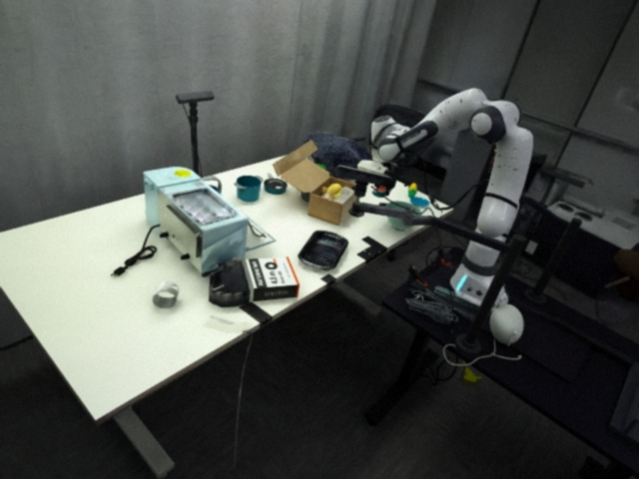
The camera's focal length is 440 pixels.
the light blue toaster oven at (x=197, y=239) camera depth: 4.7 feet
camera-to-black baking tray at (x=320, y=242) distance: 6.0 feet
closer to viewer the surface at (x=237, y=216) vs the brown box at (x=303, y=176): The surface at (x=237, y=216)
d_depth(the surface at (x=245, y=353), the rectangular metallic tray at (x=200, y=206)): 2.4 feet
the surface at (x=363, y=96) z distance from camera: 10.5 feet
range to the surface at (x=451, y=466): 6.3 feet
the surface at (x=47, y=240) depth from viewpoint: 5.2 feet
